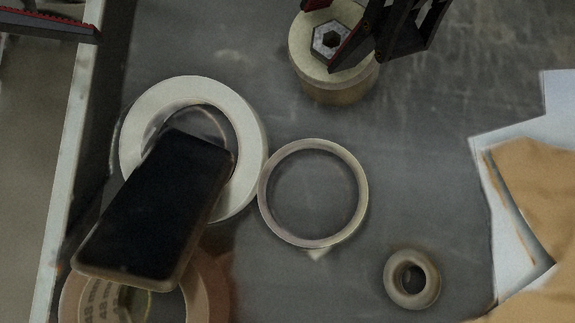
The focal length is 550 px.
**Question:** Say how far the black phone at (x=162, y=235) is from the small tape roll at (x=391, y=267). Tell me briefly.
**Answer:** About 17.9 cm.

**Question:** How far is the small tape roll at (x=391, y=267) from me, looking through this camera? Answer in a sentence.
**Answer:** It's 43.1 cm away.

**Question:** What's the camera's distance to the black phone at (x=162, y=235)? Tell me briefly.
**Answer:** Roughly 40.0 cm from the viewpoint.

